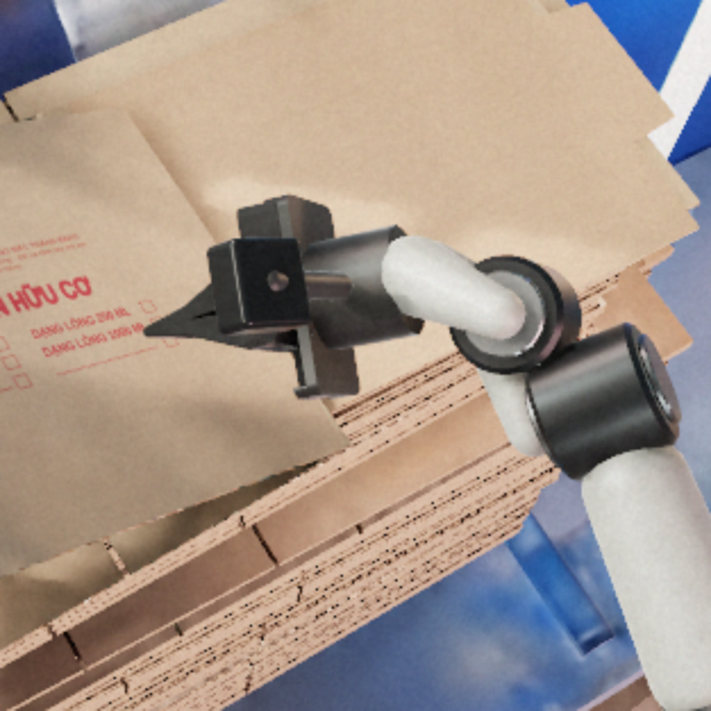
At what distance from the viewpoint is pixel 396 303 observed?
2.586 ft

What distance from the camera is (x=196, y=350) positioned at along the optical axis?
3.077ft

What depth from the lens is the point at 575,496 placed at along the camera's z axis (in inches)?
66.23

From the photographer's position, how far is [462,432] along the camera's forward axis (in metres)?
1.226

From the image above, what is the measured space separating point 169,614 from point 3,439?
0.337 metres

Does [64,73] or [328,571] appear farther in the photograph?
[328,571]

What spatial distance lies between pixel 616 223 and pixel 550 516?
67.7 centimetres

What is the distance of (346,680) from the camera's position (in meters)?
1.569

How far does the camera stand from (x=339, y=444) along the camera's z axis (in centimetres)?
94.8

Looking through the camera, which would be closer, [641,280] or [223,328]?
[223,328]

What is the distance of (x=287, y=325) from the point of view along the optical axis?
740mm

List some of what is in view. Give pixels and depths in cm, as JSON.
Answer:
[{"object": "brown cardboard sheet", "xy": [144, 57], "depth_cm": 107.2}]

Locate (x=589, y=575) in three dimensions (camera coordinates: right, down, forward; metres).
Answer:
(0.241, 0.227, 1.644)

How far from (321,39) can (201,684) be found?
0.596m

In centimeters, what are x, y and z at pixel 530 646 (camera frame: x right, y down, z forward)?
(17.5, 29.2, 160.4)

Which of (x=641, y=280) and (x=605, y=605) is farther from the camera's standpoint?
(x=605, y=605)

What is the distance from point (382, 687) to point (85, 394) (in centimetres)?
77.4

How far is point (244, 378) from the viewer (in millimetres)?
943
